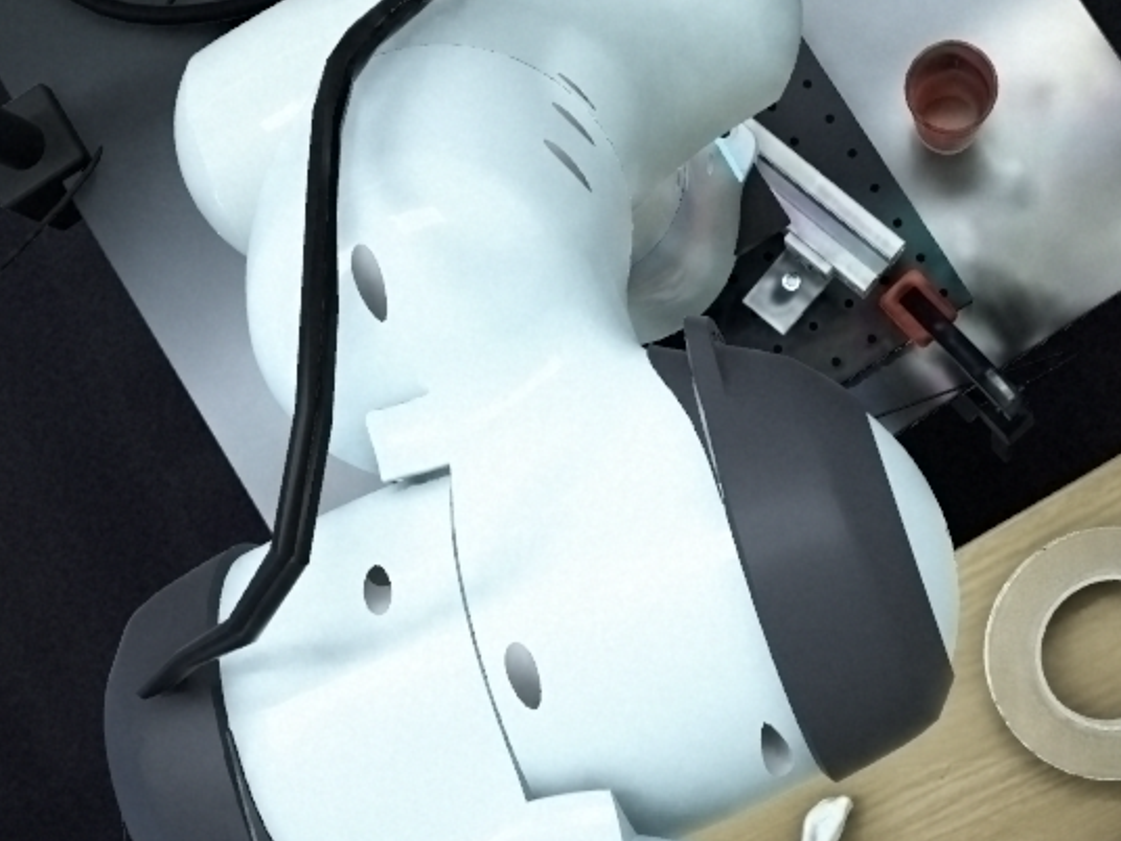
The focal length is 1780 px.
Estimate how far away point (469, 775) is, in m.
0.41
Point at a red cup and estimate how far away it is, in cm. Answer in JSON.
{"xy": [950, 124], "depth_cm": 108.2}
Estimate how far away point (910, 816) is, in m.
0.96
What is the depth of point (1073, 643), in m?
0.96
